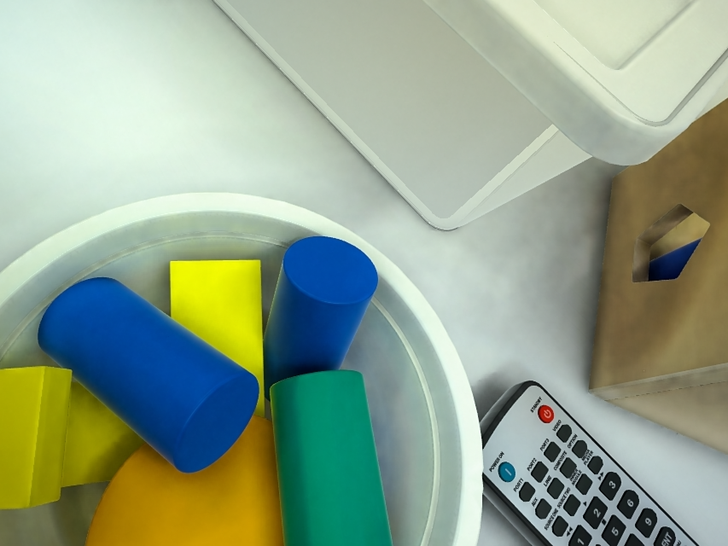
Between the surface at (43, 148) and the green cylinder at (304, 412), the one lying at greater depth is the surface at (43, 148).
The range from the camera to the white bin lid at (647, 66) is 0.144 metres.
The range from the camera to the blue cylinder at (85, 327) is 0.129 metres.
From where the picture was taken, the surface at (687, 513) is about 0.236 metres away.
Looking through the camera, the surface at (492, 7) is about 0.135 metres away.
